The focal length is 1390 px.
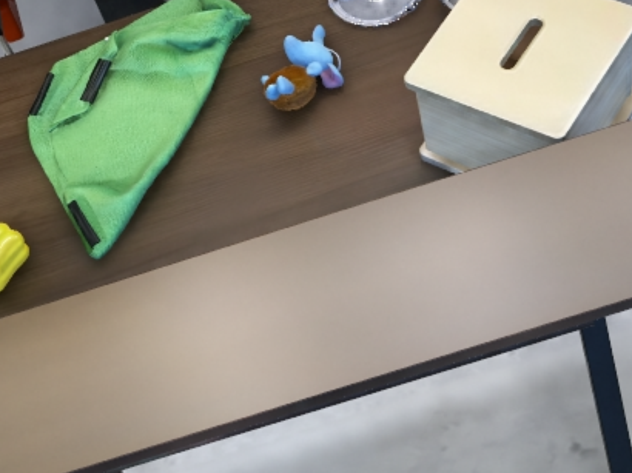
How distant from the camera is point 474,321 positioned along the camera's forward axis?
101.4 centimetres

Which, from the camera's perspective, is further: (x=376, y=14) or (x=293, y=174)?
(x=376, y=14)

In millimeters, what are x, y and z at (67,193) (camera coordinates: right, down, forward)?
(-231, -40, 1281)

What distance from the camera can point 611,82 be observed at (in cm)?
118.0

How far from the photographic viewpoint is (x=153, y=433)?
1011 millimetres

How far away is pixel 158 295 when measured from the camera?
107.2 cm

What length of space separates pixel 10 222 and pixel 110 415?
339 mm

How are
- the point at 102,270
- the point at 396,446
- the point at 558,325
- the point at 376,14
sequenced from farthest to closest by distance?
the point at 396,446
the point at 376,14
the point at 102,270
the point at 558,325

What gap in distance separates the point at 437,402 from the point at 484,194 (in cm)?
86.2

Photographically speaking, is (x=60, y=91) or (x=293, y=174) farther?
(x=60, y=91)

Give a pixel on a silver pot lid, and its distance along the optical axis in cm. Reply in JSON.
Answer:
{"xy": [369, 2], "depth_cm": 136.0}

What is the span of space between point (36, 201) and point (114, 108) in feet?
0.39

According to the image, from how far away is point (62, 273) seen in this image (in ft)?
4.13

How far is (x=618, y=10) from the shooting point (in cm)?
116.2

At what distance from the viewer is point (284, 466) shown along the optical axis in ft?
6.17

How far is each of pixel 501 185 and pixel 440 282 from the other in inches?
3.77

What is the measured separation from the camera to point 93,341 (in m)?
1.06

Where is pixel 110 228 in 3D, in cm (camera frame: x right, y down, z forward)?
(-18.8, -0.7, 125.9)

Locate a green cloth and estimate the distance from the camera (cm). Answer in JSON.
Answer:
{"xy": [154, 68], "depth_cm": 135.0}
